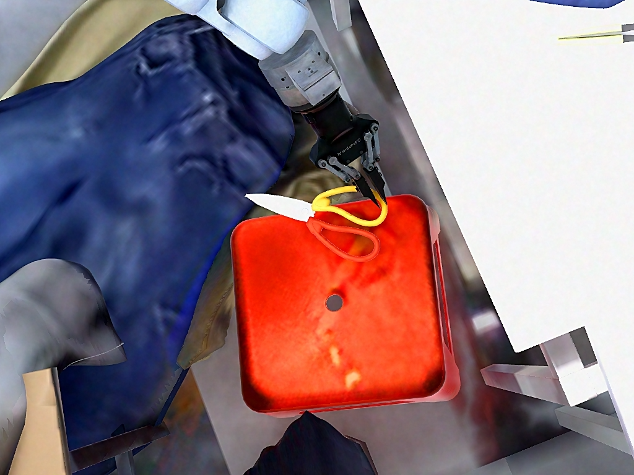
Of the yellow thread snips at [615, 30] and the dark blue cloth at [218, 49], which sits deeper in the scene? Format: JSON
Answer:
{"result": "dark blue cloth"}
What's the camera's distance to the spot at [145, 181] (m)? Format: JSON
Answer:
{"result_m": 1.49}
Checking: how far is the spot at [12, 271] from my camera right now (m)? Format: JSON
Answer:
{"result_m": 1.50}
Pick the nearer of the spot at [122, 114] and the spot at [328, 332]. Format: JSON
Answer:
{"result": "spot at [328, 332]"}
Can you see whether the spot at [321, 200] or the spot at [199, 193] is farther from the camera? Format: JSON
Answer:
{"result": "spot at [199, 193]"}
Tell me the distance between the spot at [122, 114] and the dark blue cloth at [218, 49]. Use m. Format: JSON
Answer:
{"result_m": 0.21}
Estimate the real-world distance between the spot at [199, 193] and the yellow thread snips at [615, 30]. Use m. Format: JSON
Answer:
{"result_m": 0.84}
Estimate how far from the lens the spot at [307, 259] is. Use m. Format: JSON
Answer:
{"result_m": 1.13}
